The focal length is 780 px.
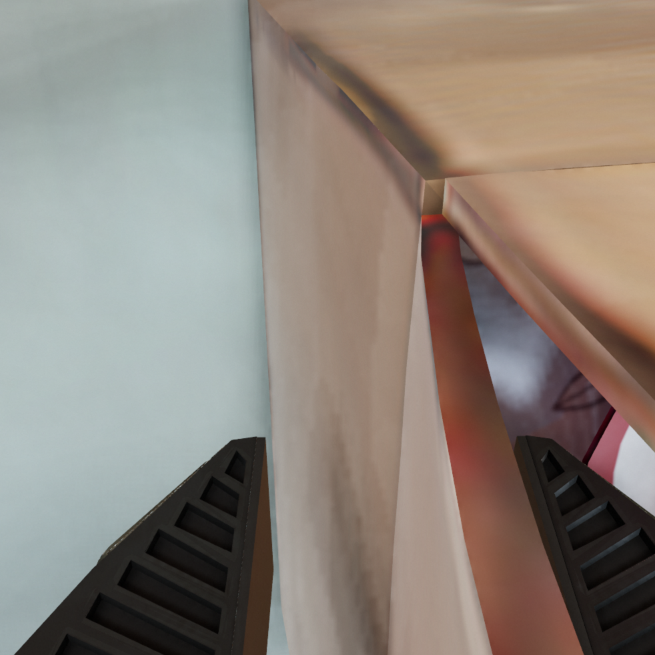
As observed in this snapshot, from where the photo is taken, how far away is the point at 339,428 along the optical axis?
11.5 centimetres

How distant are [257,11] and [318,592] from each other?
12.3 cm

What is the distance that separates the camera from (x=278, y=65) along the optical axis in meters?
0.141

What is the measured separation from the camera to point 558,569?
83mm

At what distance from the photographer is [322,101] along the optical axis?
0.336 ft

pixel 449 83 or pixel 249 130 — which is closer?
pixel 449 83

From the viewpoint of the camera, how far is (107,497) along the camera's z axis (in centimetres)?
25.0

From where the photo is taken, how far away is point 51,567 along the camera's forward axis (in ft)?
0.858

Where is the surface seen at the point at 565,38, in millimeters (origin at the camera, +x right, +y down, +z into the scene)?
(35, -42, 114)

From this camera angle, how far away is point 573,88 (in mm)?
89

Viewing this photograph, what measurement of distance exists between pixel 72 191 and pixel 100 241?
0.015 metres

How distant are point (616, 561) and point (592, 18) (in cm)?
8.9

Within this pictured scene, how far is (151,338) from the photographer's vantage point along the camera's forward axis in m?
0.224

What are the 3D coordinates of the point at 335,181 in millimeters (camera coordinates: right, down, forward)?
(1, -19, 100)

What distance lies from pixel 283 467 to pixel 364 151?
5.69 inches

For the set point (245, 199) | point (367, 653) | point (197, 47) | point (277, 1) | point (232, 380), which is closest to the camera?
point (367, 653)

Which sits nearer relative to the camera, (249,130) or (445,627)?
(445,627)

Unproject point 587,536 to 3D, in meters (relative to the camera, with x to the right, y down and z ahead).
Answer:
(0.029, 0.024, 0.088)

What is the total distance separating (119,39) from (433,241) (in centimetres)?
15.2

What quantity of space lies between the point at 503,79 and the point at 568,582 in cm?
5.8

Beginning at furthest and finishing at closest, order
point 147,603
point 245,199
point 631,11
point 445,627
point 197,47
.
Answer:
1. point 245,199
2. point 197,47
3. point 631,11
4. point 147,603
5. point 445,627

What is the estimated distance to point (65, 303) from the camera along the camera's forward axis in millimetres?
215
